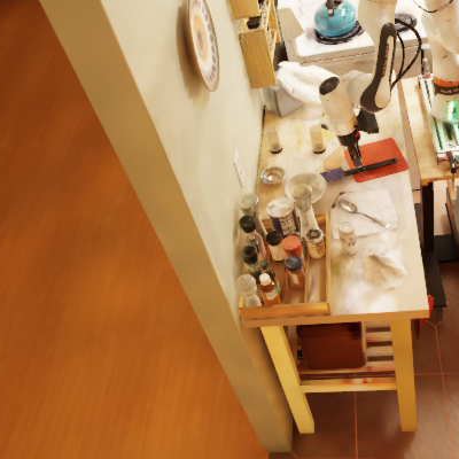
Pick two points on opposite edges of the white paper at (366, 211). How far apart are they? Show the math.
Actual span ≈ 20.7 cm
Opposite edges: (330, 216), (394, 208)
Span in the image = √((394 - 330)² + (216 - 208)²) = 64 px
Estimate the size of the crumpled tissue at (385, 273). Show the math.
Actual span ≈ 12.6 cm
Opposite edges: (362, 265), (403, 280)
Span in the image = √((403 - 362)² + (280 - 265)²) = 44 px
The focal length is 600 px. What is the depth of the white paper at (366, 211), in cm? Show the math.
Distance from the camera = focal length · actual span / span in the image = 600 · 20.7 / 64 = 194.1 cm
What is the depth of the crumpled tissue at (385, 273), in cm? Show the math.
Distance from the camera = focal length · actual span / span in the image = 600 · 12.6 / 44 = 171.8 cm
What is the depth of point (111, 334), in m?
3.036
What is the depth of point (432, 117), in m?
2.219
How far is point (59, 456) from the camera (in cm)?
263.8
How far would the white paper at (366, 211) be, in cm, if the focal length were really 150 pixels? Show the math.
Distance from the camera = focal length · actual span / span in the image = 150 · 20.7 / 64 = 48.5 cm
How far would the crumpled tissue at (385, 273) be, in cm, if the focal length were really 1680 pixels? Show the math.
Distance from the camera = focal length · actual span / span in the image = 1680 · 12.6 / 44 = 481.1 cm
